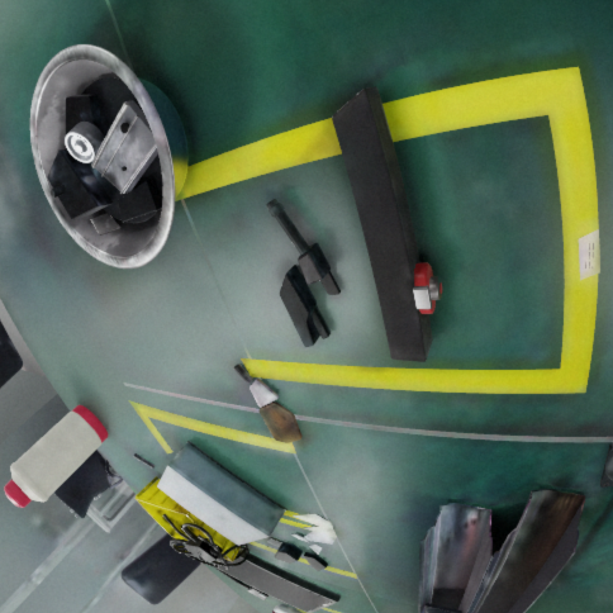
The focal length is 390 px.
[request] What's the z-distance of the white bottle at (39,481) from the camera (metres)?
[reply] 0.543
[request] Which object has the greater depth, the long grey slab at (272,579) or the black bar at (376,171)?
[reply] long grey slab
[request] Straight-line distance, the black bar at (376,171) to the long grey slab at (272,579) (metres)?
[reply] 0.881
[request] Estimate the distance from the camera to pixel (213,426). I need it in metres.
[reply] 0.444
